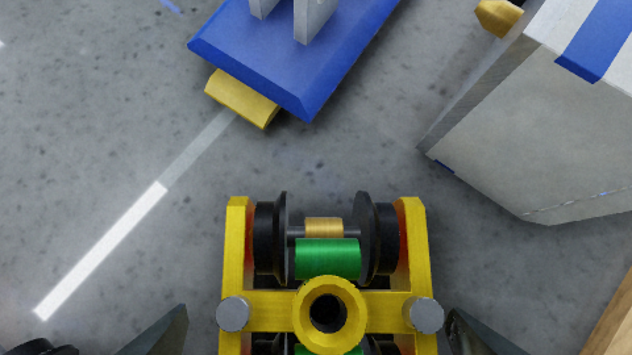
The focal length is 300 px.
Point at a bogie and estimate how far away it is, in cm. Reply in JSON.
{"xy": [395, 230], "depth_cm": 8.7}
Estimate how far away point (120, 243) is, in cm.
11.5
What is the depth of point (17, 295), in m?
0.111
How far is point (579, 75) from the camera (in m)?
0.063
